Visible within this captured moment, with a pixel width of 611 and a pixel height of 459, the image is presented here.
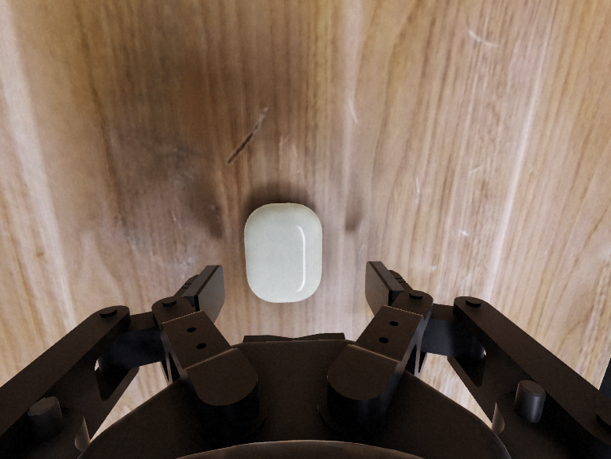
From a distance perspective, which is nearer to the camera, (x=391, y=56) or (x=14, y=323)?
(x=391, y=56)

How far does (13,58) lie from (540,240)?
324mm

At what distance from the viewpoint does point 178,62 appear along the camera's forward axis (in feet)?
0.497

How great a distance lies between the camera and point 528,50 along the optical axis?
160 millimetres

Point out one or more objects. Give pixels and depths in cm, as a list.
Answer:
- small white case [297,276]: 16.4 cm

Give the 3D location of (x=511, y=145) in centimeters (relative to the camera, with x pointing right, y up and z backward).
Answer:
(12.5, 5.1, -17.3)

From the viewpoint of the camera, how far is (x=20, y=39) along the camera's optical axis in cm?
14.5

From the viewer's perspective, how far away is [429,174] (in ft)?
0.575

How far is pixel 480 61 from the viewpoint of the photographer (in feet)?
0.525

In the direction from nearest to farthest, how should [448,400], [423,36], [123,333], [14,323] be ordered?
[448,400] → [123,333] → [423,36] → [14,323]

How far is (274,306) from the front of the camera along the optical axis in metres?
0.193

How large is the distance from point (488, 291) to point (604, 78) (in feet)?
0.468

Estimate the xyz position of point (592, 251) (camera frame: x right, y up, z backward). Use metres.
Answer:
(0.197, -0.015, -0.196)

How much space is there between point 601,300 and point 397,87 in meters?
0.214

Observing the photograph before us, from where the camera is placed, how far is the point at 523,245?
19.2cm

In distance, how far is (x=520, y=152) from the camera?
0.175m

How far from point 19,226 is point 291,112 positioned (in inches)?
6.84

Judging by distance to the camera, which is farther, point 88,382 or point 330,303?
point 330,303
